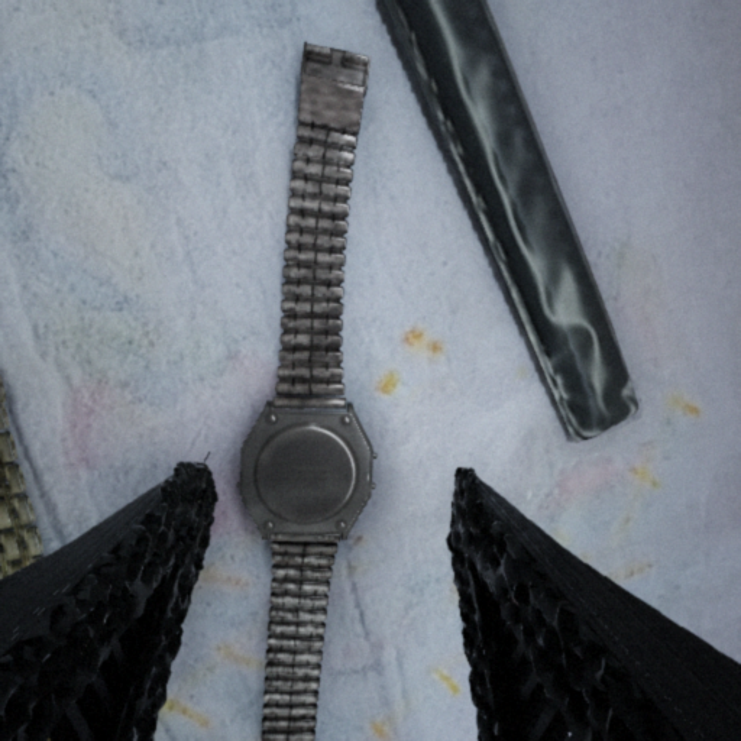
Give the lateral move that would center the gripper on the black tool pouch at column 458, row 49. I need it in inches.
1.2 in right.

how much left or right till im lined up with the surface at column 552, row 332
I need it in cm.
5.8 cm right.

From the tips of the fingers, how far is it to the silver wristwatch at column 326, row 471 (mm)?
12 mm.

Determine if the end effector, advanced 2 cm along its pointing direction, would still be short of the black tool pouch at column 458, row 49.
Yes.

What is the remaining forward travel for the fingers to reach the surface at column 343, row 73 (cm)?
5.8 cm.

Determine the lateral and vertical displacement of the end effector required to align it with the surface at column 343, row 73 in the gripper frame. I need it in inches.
0.2 in right, 3.3 in up.

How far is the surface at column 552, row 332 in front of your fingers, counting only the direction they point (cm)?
3.0 cm.

